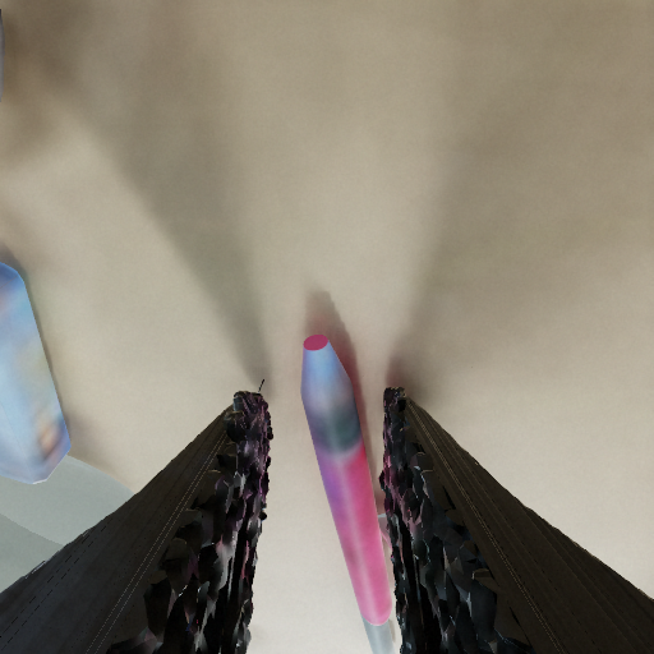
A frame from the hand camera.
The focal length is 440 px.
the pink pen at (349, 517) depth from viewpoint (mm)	91
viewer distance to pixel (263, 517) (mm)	77
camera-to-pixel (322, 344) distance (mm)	69
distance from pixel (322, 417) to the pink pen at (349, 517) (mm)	31
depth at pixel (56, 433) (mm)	103
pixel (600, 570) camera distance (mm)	35
